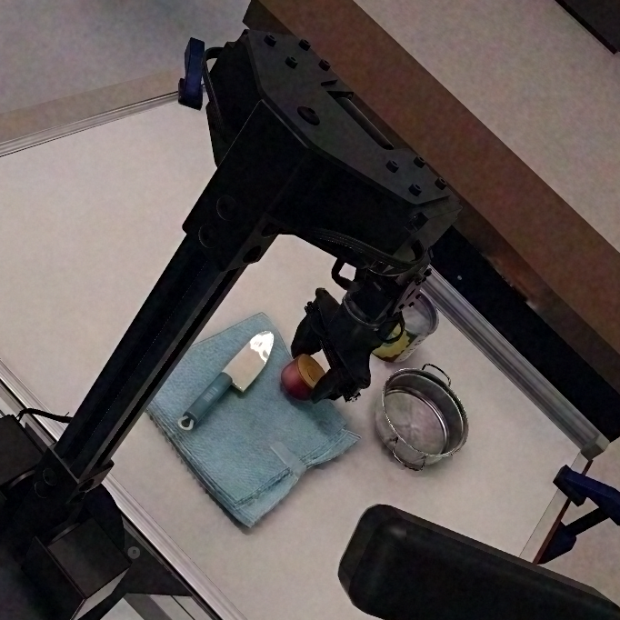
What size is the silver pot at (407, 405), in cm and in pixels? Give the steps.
True size: about 9.6 cm
Edges: (396, 370), (440, 458)
Apparent size = sqrt((440 - 396)^2 + (458 - 370)^2) = 98 px
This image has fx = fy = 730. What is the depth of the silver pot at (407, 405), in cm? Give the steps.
Depth = focal length * true size / apparent size = 730 * 9.6 / 98 = 71.5 cm
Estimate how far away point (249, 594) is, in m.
0.554
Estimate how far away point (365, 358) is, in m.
0.617
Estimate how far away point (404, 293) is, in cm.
54.4
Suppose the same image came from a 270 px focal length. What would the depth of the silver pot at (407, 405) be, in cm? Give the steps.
Depth = focal length * true size / apparent size = 270 * 9.6 / 98 = 26.4 cm
